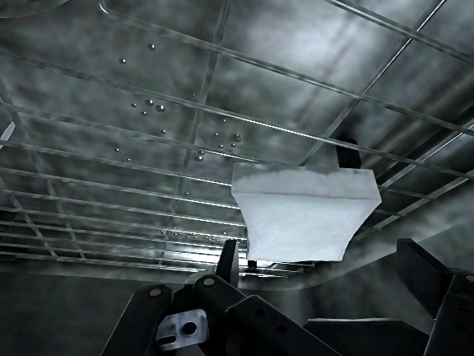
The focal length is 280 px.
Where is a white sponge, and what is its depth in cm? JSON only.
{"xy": [320, 226], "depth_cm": 16.7}
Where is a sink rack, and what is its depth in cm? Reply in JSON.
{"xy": [0, 227], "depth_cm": 24.3}
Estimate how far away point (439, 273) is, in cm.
11.4
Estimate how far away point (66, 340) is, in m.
0.27
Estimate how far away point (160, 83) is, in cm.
14.3
